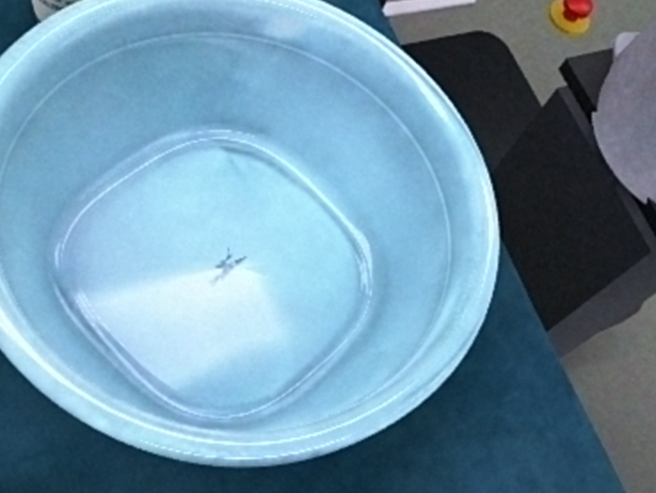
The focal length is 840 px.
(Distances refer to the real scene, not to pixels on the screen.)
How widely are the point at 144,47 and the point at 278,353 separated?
0.180 metres

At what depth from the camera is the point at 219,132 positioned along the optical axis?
0.521 m

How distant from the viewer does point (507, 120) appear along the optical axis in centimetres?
138.9

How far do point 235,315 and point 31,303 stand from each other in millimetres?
111

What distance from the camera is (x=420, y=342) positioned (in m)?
0.415

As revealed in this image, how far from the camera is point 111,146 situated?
48.2 cm

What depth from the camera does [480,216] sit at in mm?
425

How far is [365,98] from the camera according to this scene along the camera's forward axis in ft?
1.582

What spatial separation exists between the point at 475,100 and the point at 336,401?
1.051 metres

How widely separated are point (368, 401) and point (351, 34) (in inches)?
8.10

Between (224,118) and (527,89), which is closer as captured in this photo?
(224,118)

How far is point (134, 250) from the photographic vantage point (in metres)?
0.473

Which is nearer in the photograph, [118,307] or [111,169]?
[118,307]

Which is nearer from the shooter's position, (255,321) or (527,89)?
(255,321)

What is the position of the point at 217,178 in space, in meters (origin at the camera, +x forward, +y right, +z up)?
(0.506, -0.065, 0.040)

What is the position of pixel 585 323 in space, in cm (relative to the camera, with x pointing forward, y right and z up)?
(75.4, 23.7, -7.0)

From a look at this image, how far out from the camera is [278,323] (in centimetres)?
47.3

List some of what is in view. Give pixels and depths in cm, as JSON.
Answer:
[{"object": "blue basin", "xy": [315, 264], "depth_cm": 49.5}]
